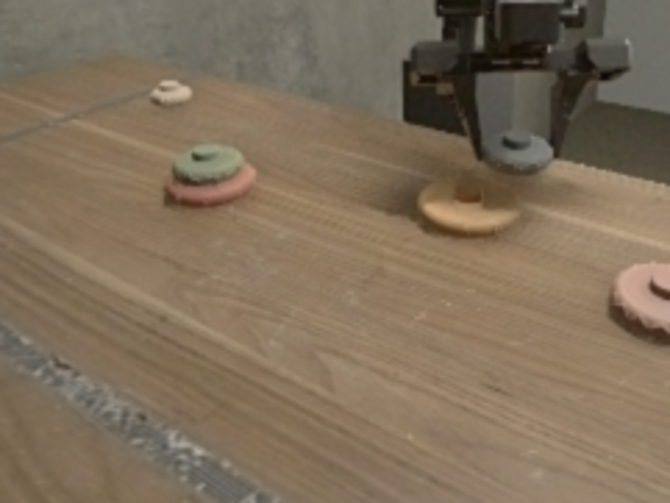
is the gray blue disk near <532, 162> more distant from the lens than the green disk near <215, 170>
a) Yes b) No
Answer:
b
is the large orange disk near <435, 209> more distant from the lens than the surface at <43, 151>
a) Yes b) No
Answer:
b
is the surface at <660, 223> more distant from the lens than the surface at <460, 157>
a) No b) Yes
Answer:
a
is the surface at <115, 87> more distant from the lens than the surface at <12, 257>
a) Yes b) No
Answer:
a
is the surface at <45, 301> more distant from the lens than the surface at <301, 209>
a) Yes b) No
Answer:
b
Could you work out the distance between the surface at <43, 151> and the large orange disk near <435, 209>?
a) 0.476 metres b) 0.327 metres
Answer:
a
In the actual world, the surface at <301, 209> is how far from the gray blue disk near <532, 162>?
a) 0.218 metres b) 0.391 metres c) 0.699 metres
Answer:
a
